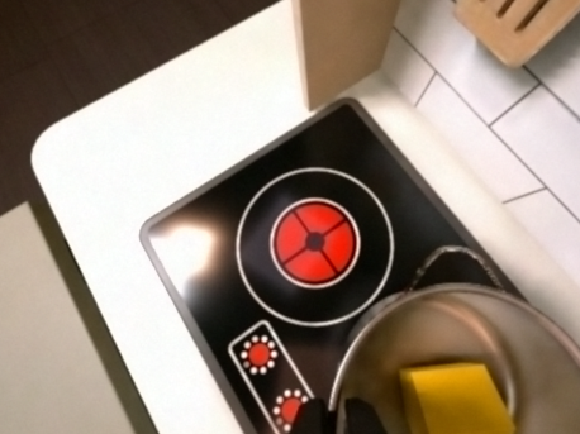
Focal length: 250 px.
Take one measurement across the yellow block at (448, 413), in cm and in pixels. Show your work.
Actual size: about 5.0 cm
Opposite edges: (406, 418), (505, 407)
Size in the image = sqrt((505 - 406)^2 + (418 - 407)^2) = 100 px
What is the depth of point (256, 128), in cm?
19.4
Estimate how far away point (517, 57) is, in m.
0.100
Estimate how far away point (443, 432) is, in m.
0.110
